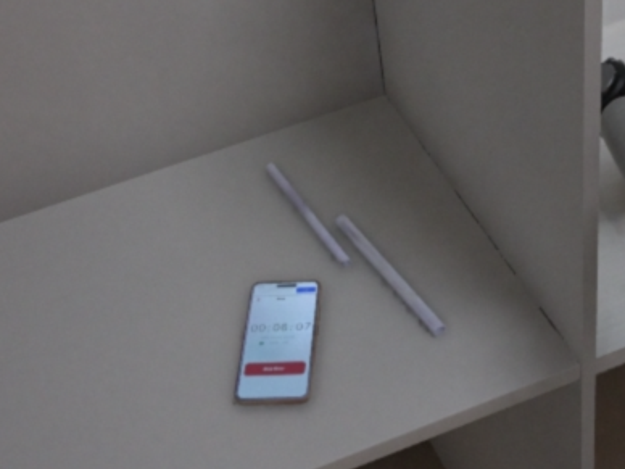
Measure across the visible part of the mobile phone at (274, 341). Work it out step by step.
Physical size ~ 8.0 cm
Endpoints: (243, 338), (315, 346)
Apparent size = sqrt((315 - 243)**2 + (346 - 338)**2) = 72 px
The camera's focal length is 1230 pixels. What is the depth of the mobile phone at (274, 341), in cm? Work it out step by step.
Depth = focal length * physical size / apparent size = 1230 * 8.0 / 72 = 136.7 cm
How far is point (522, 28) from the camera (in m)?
1.107
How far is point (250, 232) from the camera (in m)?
1.459
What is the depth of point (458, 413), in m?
1.222
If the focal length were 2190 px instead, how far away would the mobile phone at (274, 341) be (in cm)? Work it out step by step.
Depth = focal length * physical size / apparent size = 2190 * 8.0 / 72 = 243.3 cm
